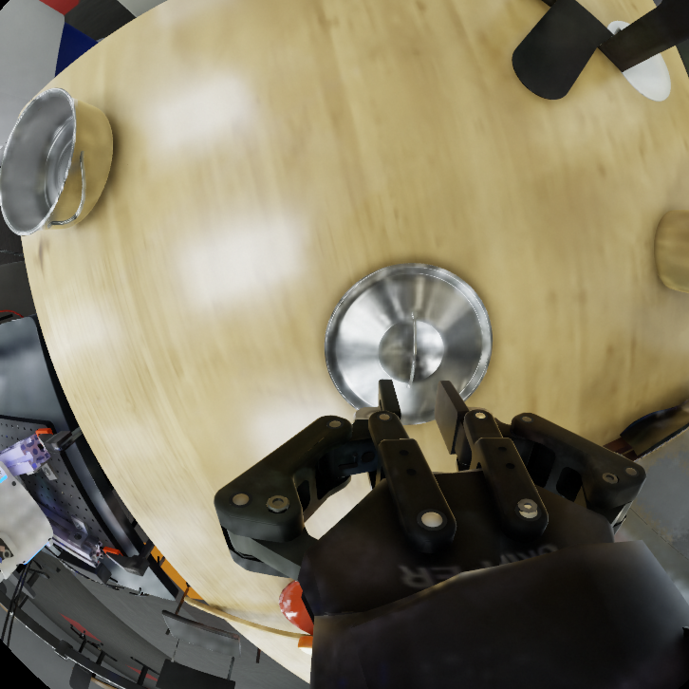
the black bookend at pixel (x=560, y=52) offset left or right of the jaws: 0.135 metres right
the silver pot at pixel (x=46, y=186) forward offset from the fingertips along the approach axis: 0.070 metres
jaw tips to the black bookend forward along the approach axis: 0.063 metres
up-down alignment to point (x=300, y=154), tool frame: 0.139 metres up
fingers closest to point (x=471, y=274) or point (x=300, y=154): Point (x=471, y=274)
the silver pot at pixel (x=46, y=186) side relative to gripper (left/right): Left
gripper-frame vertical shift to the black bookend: 0.250 metres up
